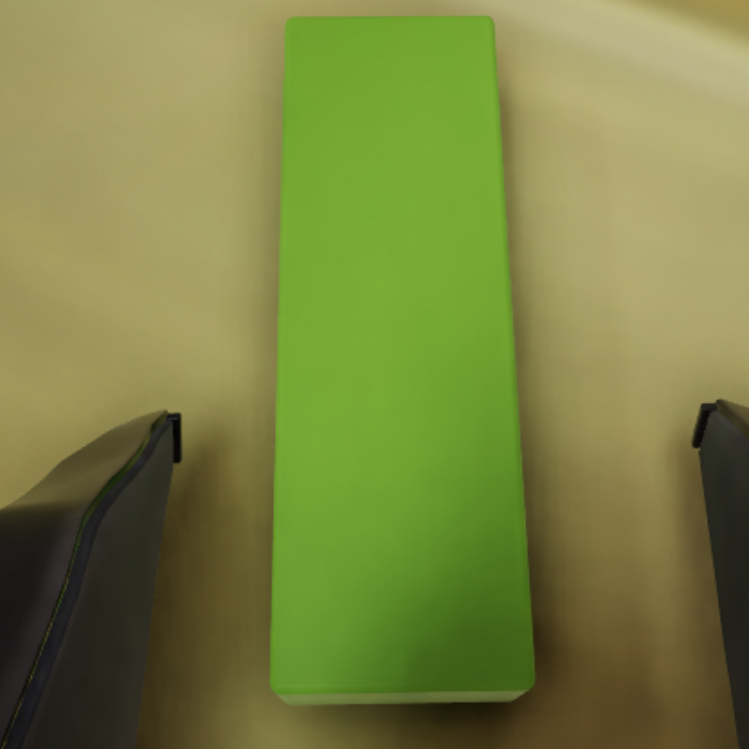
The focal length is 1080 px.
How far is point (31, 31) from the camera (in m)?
0.14
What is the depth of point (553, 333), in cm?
12.2
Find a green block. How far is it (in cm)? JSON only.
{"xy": [379, 510], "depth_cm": 10.0}
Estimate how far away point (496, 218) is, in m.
0.11
